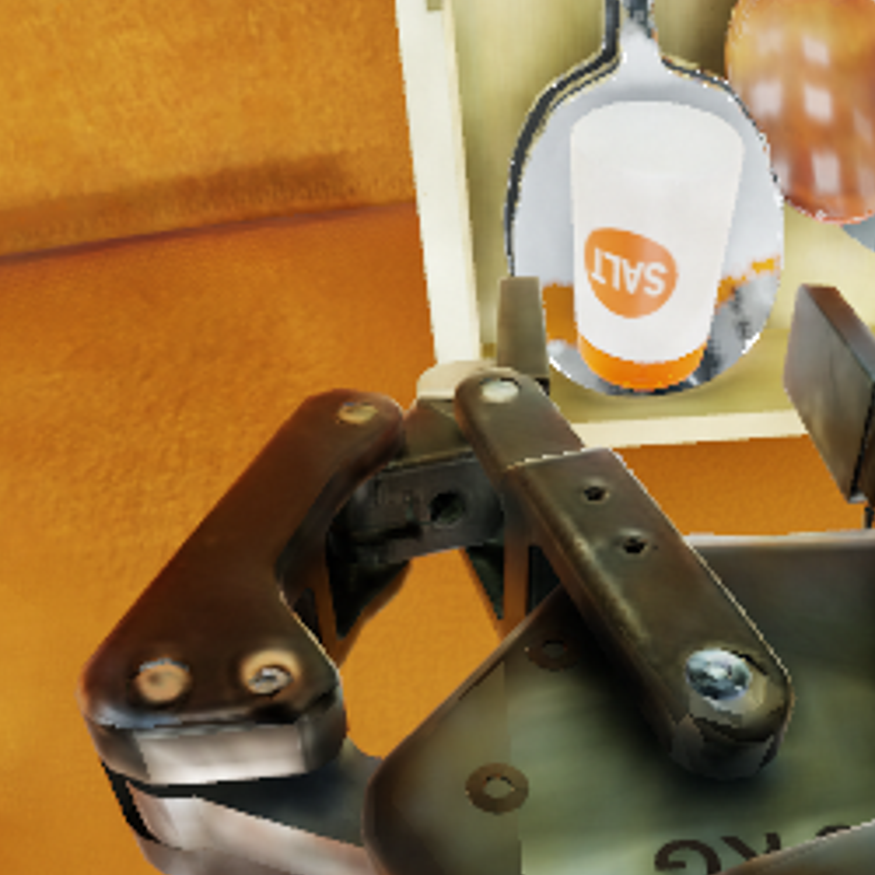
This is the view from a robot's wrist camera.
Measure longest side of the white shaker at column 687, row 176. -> 6.0 cm
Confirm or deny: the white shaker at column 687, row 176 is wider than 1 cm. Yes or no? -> yes
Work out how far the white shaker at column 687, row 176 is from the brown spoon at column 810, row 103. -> 5.5 cm
